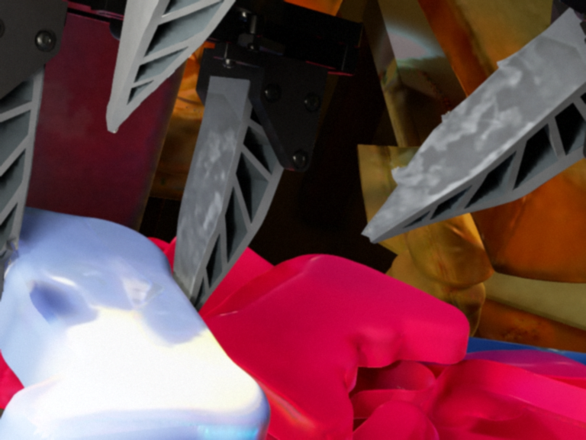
please estimate depth for the spot at pixel (x=283, y=49)
Round it.
Its depth is about 42 cm.
Can you tell me whether the spot at pixel (x=58, y=215) or the spot at pixel (x=326, y=282) is closer to the camera?
The spot at pixel (x=58, y=215), I think.
depth of the spot at pixel (x=301, y=136)
Round it.
The spot at pixel (x=301, y=136) sits about 43 cm away.
